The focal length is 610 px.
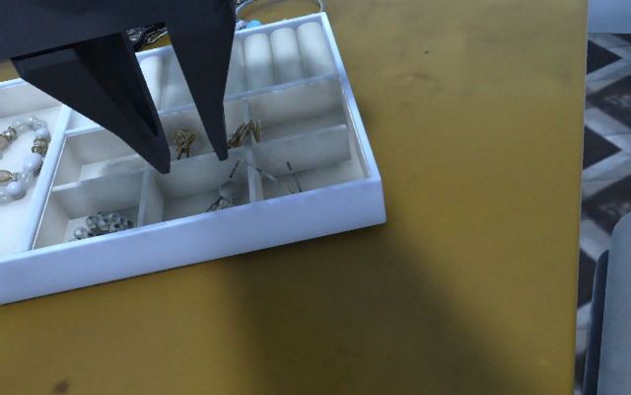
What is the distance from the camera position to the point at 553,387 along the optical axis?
193 mm

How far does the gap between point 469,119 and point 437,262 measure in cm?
9.2

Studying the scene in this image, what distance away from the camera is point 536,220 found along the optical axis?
9.62 inches

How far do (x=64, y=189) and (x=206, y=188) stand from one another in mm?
63

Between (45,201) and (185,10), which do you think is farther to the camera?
(45,201)

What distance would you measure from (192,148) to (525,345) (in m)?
0.19

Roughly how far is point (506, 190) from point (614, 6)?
114.5 cm

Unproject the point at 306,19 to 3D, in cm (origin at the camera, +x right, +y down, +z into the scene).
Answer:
(-0.5, -10.3, 35.4)

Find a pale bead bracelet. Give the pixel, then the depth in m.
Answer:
(34, 121), 0.349 m

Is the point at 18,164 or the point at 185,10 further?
the point at 18,164

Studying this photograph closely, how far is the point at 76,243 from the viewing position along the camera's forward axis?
0.795 ft

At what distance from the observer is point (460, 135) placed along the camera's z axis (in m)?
0.29

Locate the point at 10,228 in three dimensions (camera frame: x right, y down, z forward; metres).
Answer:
(-0.145, 0.015, 0.290)

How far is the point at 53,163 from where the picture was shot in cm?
28.7

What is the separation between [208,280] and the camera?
25.0 centimetres

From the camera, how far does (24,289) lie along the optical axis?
10.00 inches

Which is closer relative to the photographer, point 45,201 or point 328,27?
point 45,201

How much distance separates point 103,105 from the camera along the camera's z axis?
20.0cm
